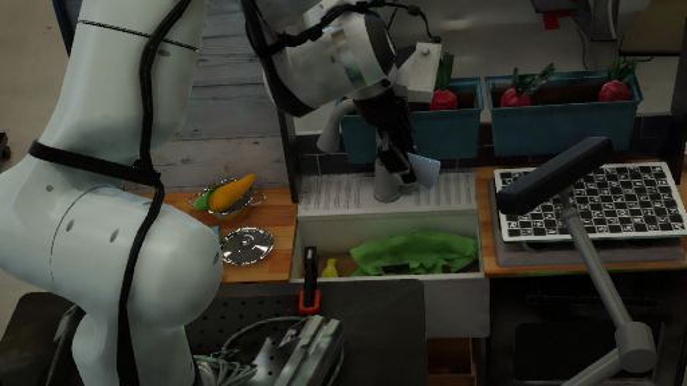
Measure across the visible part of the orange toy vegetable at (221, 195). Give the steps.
Physical span ≈ 10.9 cm
Endpoints: (205, 208), (251, 174)
Span in the image = √((251 − 205)² + (208 − 174)²) = 57 px
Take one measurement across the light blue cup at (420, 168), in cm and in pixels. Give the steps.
Physical span ≈ 4.4 cm
Endpoints: (417, 183), (424, 156)
Span in the image = √((424 − 417)² + (183 − 156)²) = 28 px
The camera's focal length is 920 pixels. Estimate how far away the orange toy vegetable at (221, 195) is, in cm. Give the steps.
Depth = focal length × physical span / span in the image = 920 × 10.9 / 57 = 175.9 cm
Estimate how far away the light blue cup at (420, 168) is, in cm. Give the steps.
Depth = focal length × physical span / span in the image = 920 × 4.4 / 28 = 144.6 cm
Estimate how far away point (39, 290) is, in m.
2.423
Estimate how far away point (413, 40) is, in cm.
322.4
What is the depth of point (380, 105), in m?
1.369
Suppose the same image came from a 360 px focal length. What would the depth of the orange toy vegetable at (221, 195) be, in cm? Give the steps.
Depth = focal length × physical span / span in the image = 360 × 10.9 / 57 = 68.8 cm
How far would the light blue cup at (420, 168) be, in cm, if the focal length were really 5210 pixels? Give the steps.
Depth = focal length × physical span / span in the image = 5210 × 4.4 / 28 = 818.7 cm
